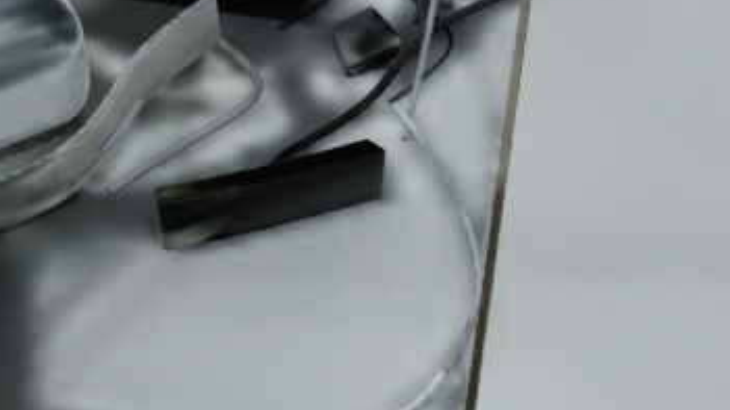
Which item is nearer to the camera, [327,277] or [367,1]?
[327,277]

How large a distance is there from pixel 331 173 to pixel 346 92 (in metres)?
0.096

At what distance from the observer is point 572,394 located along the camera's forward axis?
86.9 centimetres

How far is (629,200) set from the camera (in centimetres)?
94.1

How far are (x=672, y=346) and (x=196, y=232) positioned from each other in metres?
0.265

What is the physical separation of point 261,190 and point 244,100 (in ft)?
0.307

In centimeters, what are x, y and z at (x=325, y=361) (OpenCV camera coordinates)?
(-2.1, 8.3, 87.3)

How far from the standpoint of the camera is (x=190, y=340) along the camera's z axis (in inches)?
34.49

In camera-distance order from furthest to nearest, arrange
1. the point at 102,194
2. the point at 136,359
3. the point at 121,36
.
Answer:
the point at 121,36 → the point at 102,194 → the point at 136,359

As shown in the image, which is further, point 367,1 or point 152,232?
point 367,1

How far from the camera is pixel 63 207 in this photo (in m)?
0.920

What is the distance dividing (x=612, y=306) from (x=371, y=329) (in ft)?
0.438

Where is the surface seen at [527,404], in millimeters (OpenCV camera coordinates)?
(85, 105, 864)

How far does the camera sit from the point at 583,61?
99.8 centimetres

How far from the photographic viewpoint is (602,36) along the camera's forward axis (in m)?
1.009

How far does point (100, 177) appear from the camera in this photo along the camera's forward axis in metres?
0.932

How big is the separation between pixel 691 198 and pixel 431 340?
0.180 metres

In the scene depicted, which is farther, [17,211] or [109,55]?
[109,55]

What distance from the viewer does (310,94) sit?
38.32 inches

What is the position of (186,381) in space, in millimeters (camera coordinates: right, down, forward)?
(-94, 93, 862)

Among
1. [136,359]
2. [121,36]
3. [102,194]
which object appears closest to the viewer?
[136,359]

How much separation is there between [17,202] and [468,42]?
291 millimetres

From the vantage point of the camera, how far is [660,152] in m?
0.961
